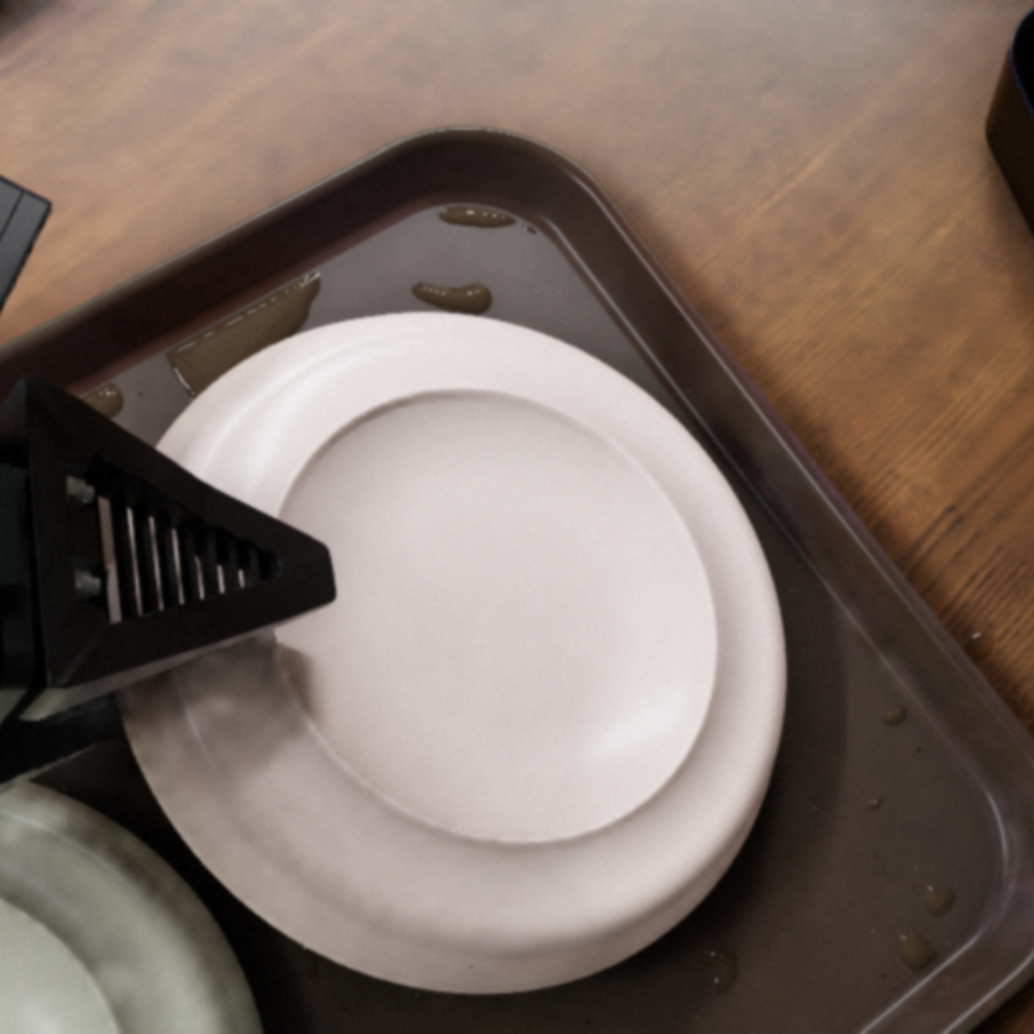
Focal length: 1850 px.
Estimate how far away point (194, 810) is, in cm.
42.1
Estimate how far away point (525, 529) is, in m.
0.48
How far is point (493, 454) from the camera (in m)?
0.48
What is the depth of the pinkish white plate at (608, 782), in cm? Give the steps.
Real size ≈ 17.5 cm
Opposite edges: (402, 985), (512, 324)
Size in the image = sqrt((512 - 402)^2 + (985 - 324)^2) = 670 px
Distance = focal length * real size / size in the image = 1850 * 17.5 / 670 = 48.3 cm
